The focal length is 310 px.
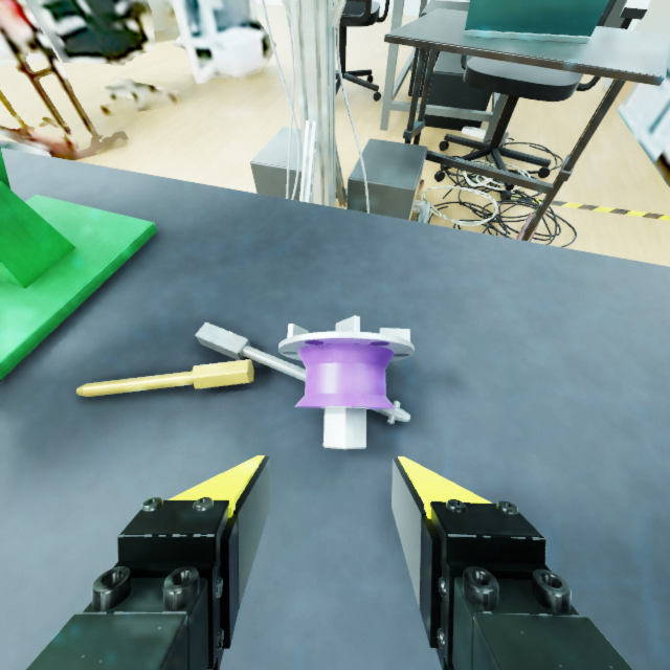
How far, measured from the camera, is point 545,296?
23.4 cm

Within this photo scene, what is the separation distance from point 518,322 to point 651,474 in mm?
107

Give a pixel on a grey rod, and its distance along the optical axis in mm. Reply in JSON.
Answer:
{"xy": [215, 338], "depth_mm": 198}

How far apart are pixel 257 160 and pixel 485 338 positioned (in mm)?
1202

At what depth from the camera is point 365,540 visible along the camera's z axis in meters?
0.147

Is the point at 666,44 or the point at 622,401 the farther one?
the point at 666,44

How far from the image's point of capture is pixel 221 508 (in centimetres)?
6.5

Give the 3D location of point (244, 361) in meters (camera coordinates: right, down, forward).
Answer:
(-0.054, 0.016, 0.185)

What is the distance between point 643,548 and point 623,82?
3.998 feet

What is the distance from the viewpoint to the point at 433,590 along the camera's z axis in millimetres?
60

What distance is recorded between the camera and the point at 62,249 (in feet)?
0.784

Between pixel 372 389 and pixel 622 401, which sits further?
pixel 622 401

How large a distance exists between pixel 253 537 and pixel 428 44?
1233 mm

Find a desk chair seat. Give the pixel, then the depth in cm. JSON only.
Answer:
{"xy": [506, 77], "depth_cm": 129.2}

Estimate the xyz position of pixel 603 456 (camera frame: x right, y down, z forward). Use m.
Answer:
(0.148, 0.067, 0.169)

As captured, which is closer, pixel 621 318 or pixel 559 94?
pixel 621 318

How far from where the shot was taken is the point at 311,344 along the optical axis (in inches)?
5.75

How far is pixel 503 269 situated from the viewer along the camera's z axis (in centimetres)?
25.1

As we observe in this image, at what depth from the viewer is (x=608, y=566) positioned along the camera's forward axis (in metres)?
0.142

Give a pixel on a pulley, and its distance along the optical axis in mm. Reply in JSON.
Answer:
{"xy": [354, 358], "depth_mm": 143}
